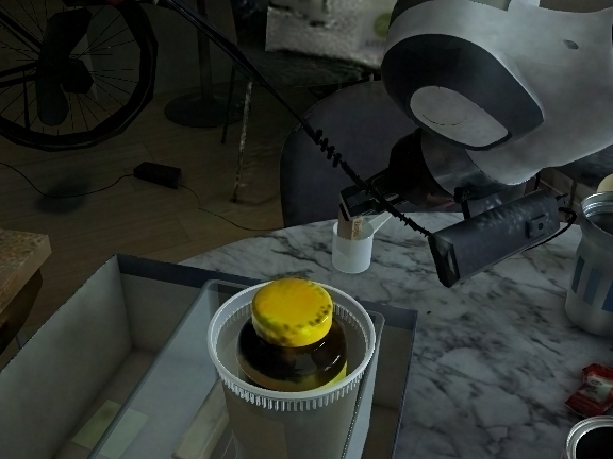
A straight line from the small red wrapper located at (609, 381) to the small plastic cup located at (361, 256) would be 272 mm long.
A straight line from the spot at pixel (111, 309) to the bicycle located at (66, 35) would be 1956 mm long.
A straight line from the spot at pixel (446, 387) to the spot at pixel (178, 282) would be 264 mm long.
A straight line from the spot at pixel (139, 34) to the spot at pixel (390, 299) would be 2016 mm long.
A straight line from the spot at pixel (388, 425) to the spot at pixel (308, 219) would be 625 mm long.
